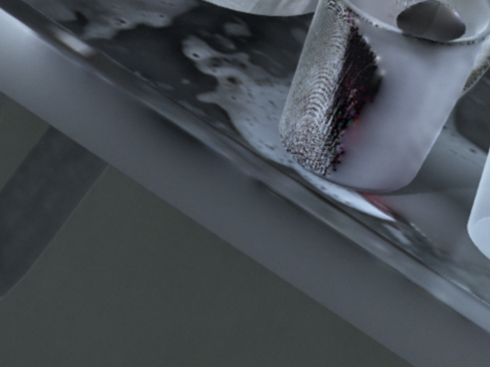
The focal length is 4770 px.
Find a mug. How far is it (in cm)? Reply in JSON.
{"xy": [348, 119], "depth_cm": 229.4}
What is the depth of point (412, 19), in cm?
223.6
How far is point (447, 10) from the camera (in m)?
2.227
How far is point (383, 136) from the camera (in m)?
2.296
